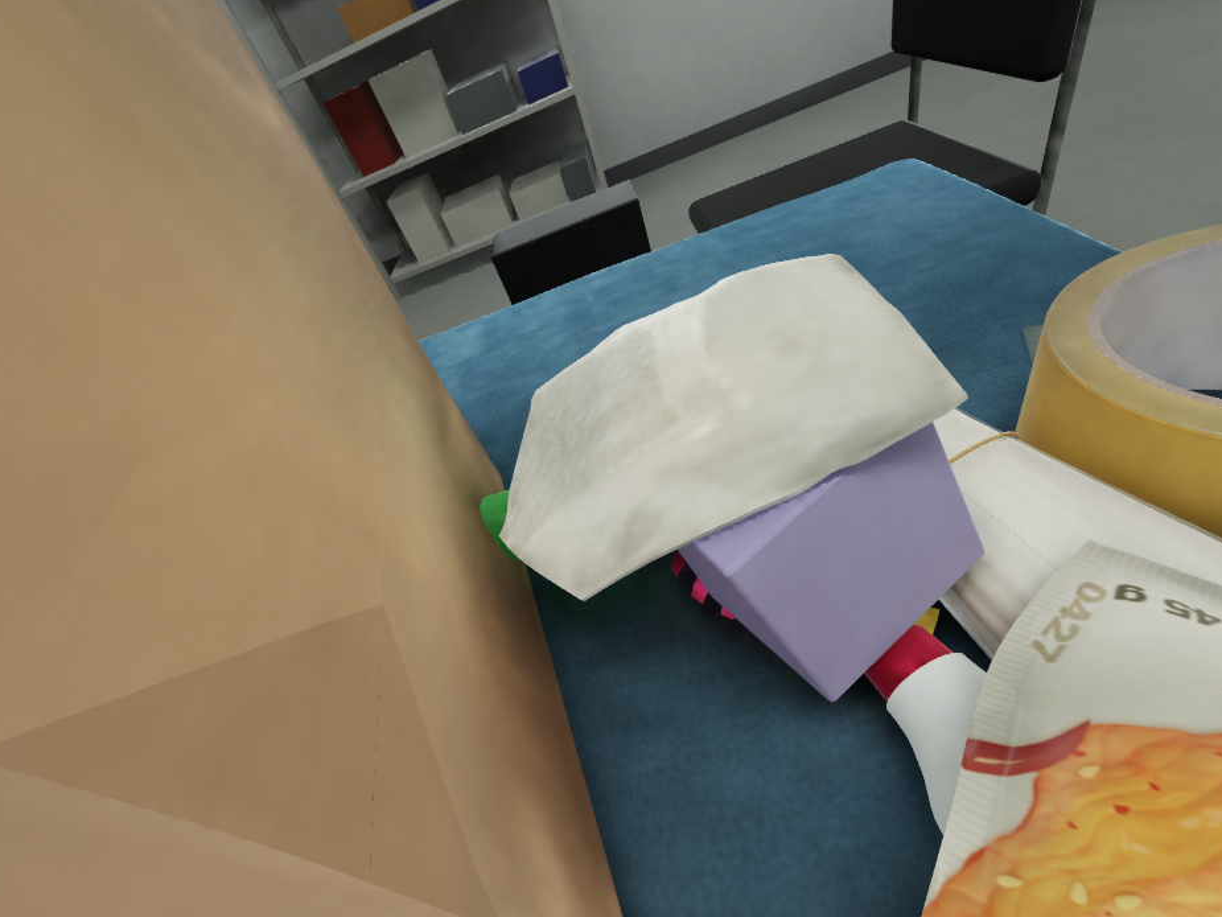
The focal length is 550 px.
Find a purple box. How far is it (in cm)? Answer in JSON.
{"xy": [898, 559], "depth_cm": 11.7}
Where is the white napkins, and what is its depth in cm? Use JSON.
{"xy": [611, 484], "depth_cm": 13.7}
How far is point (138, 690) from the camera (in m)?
0.039
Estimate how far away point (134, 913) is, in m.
0.051
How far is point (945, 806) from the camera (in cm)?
10.8
